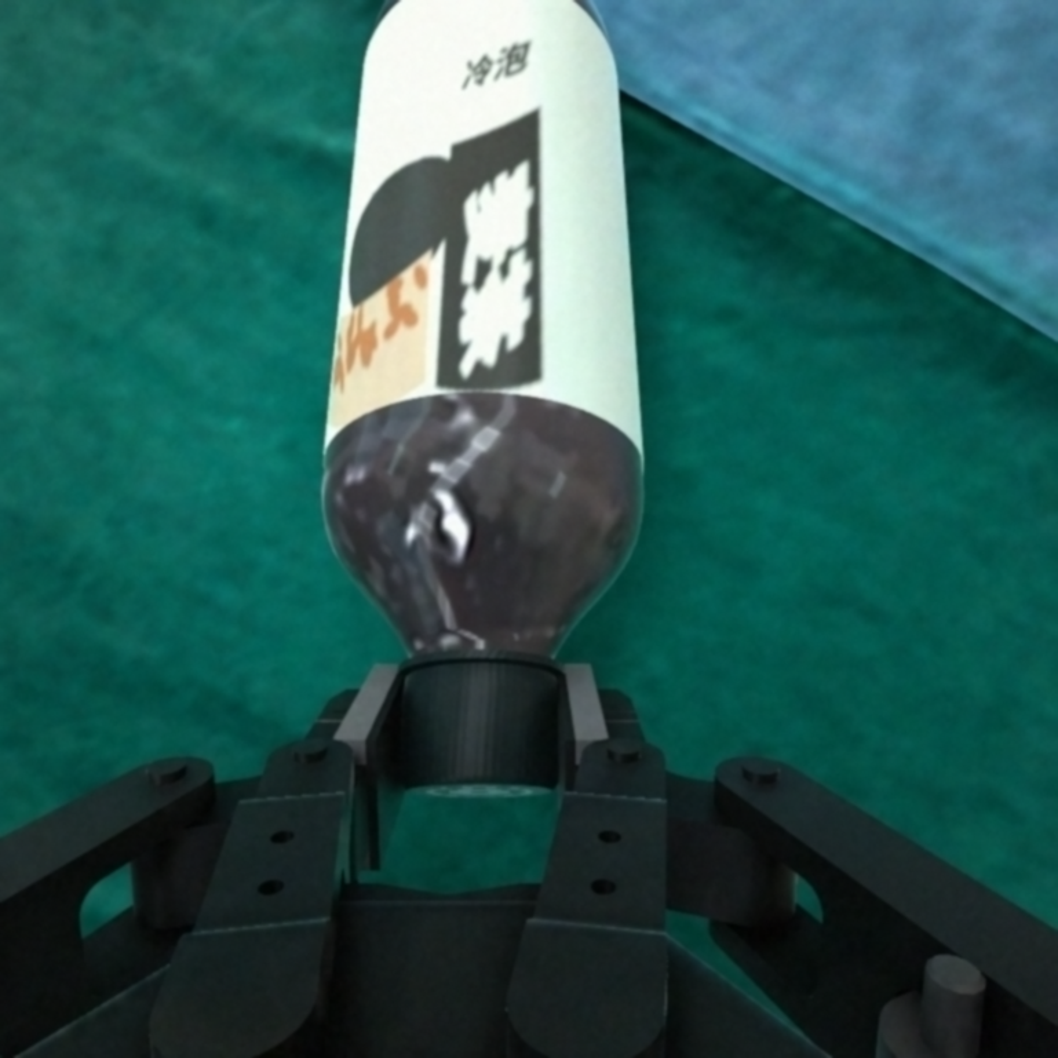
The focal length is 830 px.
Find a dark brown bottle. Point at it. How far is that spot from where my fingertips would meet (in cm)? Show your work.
Where the fingertips would meet: at (482, 725), depth: about 15.9 cm
Dark brown bottle: at (540, 445), depth: about 14.2 cm
Ahead = object depth - fingertip depth = 14.2 - 15.9 = -1.7 cm
Right of the fingertips: about 1.1 cm
Down from the fingertips: about -5.2 cm
Total distance = sqrt(ahead^2 + right^2 + down^2) = sqrt((-1.7)^2 + 1.1^2 + (-5.2)^2) = 5.6 cm
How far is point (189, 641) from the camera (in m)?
0.240
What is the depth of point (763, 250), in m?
0.250
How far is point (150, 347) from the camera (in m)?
0.247
